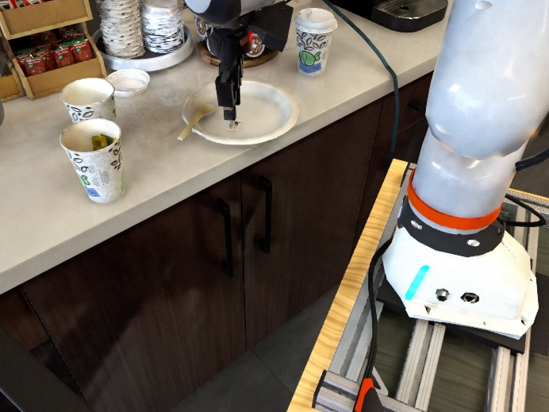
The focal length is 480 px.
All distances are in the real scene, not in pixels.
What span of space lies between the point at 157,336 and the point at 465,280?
68.3 centimetres

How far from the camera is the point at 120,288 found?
886 millimetres

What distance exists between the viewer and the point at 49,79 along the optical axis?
982 millimetres

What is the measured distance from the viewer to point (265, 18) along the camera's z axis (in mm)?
778

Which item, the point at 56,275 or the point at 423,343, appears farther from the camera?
the point at 56,275

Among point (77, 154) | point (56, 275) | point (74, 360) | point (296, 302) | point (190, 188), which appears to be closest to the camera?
point (77, 154)

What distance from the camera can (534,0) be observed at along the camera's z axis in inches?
15.58

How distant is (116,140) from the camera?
71.0cm

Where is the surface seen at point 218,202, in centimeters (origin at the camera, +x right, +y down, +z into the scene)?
(-10.7, -0.8, 92.2)

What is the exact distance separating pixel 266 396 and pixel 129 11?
1.10m

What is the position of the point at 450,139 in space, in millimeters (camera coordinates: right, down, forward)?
(161, -61, 447)

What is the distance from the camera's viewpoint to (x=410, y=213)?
0.64 metres

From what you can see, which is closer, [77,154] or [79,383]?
[77,154]

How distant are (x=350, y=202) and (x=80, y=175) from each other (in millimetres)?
773

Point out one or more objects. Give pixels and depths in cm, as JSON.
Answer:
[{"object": "paper cup", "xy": [107, 168], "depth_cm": 72.7}, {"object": "white lid", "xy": [134, 84], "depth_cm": 103.5}]

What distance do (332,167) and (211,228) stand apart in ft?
1.15

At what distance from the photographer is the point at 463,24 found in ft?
1.42

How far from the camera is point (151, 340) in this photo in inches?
41.37
